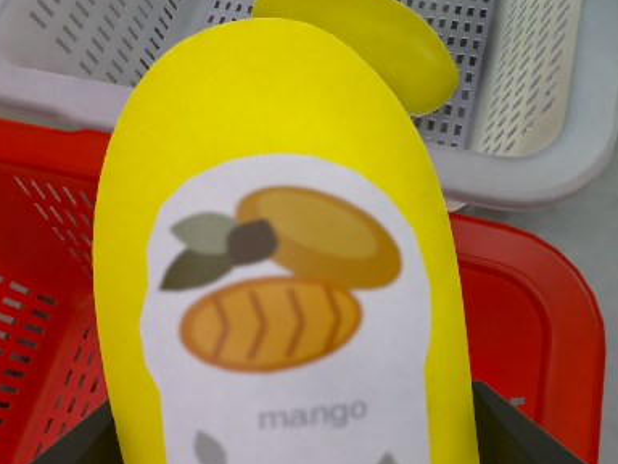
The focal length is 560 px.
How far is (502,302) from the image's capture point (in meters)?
0.186

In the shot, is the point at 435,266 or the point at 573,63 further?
the point at 573,63

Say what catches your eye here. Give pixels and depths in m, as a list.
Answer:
- yellow mango (247,89): 0.082 m

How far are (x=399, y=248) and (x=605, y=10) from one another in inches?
7.08

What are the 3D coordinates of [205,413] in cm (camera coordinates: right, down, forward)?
(-1.4, 2.4, 7.4)

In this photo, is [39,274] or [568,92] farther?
[39,274]

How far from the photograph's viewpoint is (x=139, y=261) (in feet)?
0.261

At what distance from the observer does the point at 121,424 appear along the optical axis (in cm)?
8.5

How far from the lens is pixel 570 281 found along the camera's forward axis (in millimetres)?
173

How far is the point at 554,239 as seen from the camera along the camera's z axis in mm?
286

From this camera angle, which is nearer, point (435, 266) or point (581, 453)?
point (435, 266)

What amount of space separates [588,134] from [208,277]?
0.530 feet

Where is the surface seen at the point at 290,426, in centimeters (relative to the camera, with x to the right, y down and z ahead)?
(-0.2, 2.5, 7.3)

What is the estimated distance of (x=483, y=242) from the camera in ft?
0.591

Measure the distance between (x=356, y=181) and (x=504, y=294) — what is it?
12.2 centimetres

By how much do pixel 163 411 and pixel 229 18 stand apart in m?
0.325

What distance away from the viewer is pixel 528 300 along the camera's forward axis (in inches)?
6.89

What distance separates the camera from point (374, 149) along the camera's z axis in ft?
0.276
